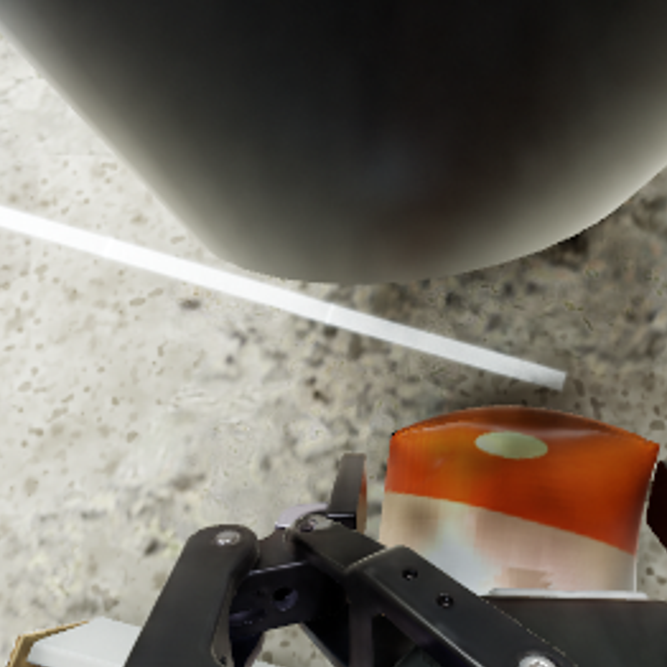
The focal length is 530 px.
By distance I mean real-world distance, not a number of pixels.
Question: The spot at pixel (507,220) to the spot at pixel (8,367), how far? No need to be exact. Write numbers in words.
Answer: Twenty-two centimetres

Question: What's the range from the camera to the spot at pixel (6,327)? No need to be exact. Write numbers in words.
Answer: Twenty-five centimetres

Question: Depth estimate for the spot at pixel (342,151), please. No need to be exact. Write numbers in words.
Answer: Eight centimetres

